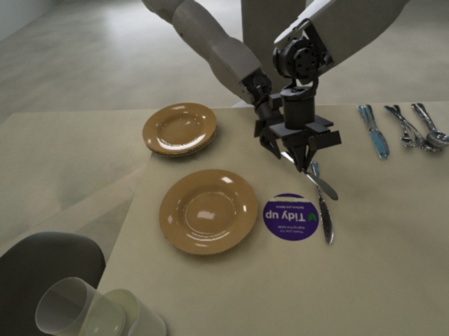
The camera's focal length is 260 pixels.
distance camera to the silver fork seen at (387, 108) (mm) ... 752
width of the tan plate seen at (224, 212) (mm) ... 222
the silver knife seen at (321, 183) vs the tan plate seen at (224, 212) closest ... silver knife
